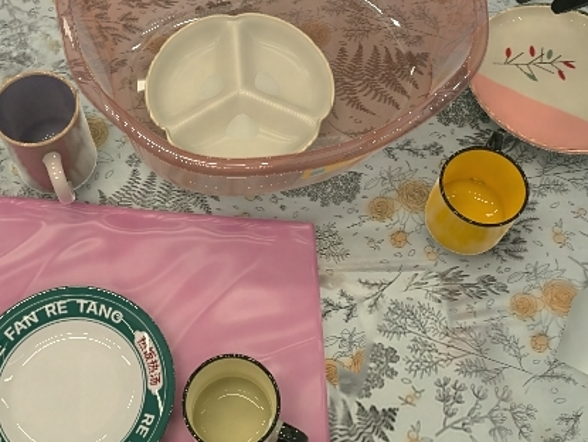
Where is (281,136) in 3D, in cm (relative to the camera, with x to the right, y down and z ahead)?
(-1.4, -9.4, 89.0)

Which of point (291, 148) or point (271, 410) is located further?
point (291, 148)

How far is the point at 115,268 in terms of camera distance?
828mm

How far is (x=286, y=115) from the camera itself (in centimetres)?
88.1

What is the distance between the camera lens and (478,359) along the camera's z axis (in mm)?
816

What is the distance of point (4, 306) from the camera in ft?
2.626

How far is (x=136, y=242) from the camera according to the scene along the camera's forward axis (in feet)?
2.759

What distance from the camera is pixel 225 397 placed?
0.777 metres

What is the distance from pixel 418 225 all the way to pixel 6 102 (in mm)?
447

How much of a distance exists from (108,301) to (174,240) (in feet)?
0.323

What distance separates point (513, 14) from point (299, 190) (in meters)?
0.337

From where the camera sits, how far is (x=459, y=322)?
830mm

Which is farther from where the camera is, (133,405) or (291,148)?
(291,148)

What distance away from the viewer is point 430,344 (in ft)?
2.685

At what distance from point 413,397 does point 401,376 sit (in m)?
0.023

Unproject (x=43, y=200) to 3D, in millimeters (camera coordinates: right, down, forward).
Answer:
(-264, -22, 836)

